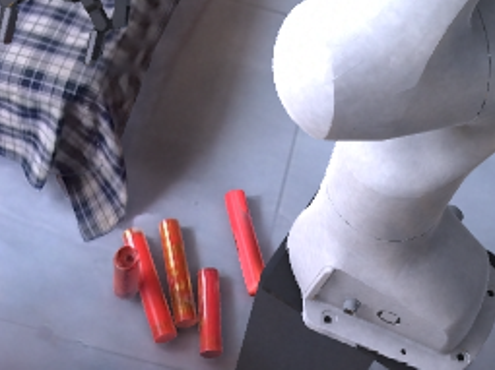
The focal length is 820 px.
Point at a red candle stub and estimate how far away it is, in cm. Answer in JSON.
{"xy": [127, 268], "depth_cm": 124.5}
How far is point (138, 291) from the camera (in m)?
1.332
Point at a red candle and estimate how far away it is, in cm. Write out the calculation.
Pixel: (146, 287)
Endpoints: (130, 228), (166, 340)
Size in the image = √((166 - 130)² + (340 - 228)²) = 118 px
Actual size ≈ 19.5 cm
Depth = focal length × actual size / size in the image = 820 × 19.5 / 118 = 135.5 cm
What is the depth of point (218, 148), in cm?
152.9
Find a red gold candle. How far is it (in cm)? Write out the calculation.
Pixel: (177, 268)
Endpoints: (167, 219), (187, 327)
Size in the image = √((187 - 167)² + (327 - 219)²) = 110 px
Actual size ≈ 18.4 cm
Depth = focal length × actual size / size in the image = 820 × 18.4 / 110 = 137.2 cm
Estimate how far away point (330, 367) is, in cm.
89.3
